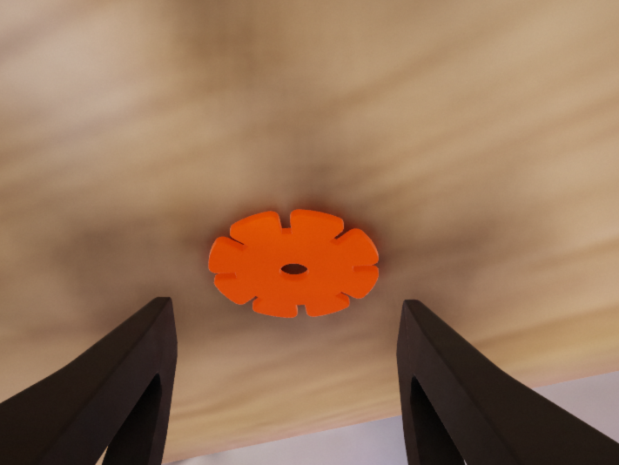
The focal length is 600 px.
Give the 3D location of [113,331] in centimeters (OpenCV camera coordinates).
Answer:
(-3.1, 1.6, 9.4)

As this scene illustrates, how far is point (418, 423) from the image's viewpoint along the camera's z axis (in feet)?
0.339

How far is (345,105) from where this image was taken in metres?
0.089

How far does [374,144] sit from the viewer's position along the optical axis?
0.312 feet

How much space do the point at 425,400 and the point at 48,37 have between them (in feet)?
0.271

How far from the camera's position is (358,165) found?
99 millimetres

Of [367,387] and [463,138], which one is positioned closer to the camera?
[463,138]

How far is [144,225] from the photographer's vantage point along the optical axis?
0.110m

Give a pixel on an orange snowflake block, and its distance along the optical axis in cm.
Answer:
[251, 261], 11.4 cm

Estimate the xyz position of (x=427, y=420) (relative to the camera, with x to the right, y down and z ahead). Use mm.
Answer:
(20, 32, 104)

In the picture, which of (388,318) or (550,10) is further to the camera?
(388,318)

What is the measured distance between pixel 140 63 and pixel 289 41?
0.021 metres

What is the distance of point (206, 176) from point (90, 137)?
19 mm

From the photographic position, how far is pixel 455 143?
0.095 meters

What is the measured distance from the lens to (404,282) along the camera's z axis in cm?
12.4

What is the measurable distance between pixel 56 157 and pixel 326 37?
0.159ft

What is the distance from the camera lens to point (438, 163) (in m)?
0.098
